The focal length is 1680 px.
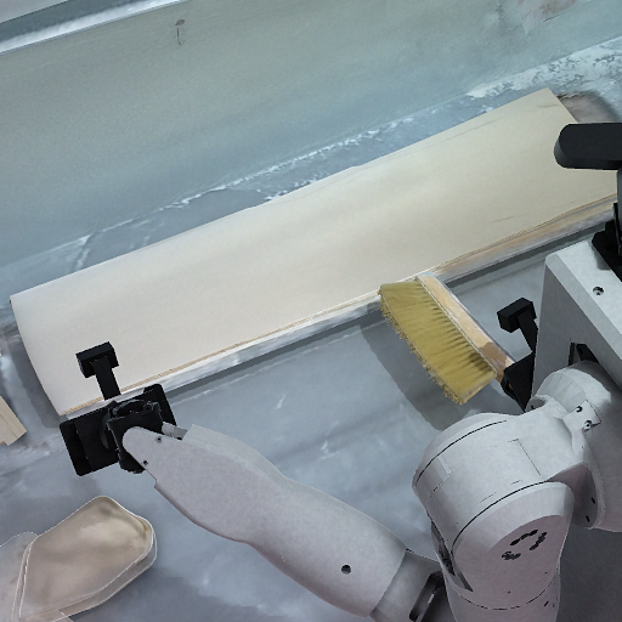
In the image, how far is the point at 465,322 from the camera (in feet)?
7.474

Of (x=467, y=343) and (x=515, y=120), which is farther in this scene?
(x=515, y=120)

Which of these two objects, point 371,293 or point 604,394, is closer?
point 604,394

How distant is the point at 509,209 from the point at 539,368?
34.79 inches

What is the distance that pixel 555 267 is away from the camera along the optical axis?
1.513m

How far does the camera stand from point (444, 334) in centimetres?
226.6

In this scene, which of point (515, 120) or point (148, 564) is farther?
point (515, 120)

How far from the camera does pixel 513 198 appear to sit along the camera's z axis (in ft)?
8.186

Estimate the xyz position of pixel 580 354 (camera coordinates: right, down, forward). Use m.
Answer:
(0.246, 0.039, 1.536)

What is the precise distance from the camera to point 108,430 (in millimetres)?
1914

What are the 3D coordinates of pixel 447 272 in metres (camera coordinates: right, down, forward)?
(0.197, -0.055, 2.420)

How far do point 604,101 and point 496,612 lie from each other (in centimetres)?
124.6

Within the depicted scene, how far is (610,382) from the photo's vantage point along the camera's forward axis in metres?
1.477

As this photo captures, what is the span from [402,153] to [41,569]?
86.4 centimetres

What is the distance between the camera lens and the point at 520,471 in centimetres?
144.3

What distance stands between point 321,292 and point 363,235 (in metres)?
0.126

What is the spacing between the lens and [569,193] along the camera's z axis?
2.494m
